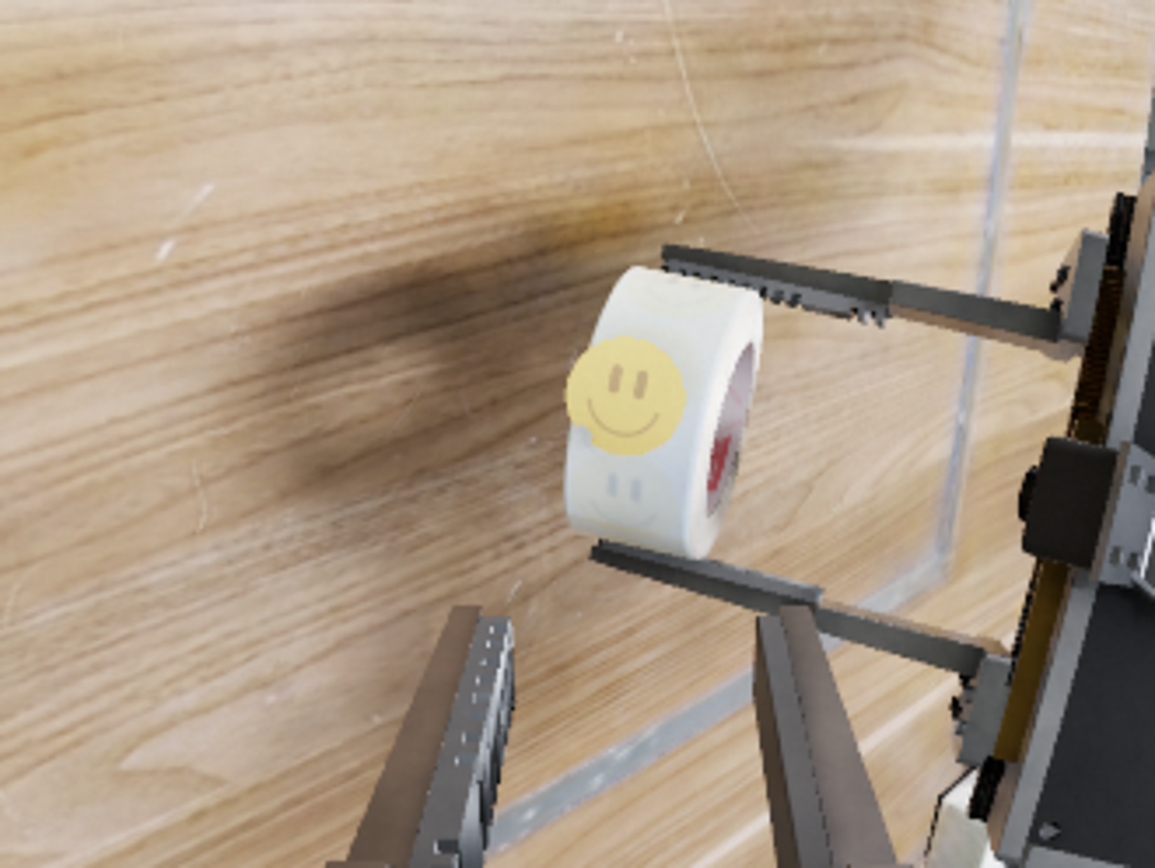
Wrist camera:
Hey, how wide's the yellow smiley sticker at [631, 414]?
From the image, the width of the yellow smiley sticker at [631, 414] is estimated at 2.5 cm.
How much distance separates the camera from the white roll at [712, 323]?
The camera sees the white roll at [712, 323] at a depth of 25.8 cm.
